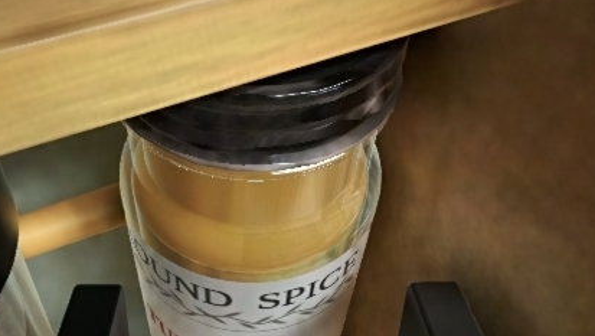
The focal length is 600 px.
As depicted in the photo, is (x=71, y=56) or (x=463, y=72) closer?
(x=71, y=56)

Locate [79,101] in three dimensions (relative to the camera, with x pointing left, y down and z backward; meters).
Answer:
(0.018, -0.006, -0.049)

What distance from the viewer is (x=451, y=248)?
10.1 cm

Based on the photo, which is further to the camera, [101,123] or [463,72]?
[463,72]

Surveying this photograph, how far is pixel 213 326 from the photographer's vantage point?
10.4cm

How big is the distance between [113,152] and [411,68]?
82 mm

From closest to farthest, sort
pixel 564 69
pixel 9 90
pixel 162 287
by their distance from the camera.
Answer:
pixel 9 90
pixel 564 69
pixel 162 287

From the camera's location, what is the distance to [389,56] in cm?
7.4

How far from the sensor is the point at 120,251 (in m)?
0.174

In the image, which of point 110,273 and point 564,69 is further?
point 110,273

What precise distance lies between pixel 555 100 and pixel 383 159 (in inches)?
1.63

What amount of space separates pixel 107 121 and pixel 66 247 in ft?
0.401

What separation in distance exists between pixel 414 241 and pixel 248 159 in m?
0.047

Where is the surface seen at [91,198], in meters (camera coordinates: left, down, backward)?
(0.046, 0.007, -0.130)

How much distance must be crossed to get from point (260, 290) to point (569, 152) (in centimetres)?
4.7

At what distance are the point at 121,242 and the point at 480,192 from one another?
114 mm

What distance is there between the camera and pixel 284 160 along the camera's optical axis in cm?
7.5

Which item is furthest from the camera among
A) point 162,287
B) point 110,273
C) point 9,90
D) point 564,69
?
point 110,273

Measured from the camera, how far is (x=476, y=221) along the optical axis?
93mm

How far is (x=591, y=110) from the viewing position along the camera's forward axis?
69mm

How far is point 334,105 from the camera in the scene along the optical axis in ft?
0.236

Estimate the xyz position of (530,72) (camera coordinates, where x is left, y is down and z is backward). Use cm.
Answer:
(-2.7, -1.1, -7.5)

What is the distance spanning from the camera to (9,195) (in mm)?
81
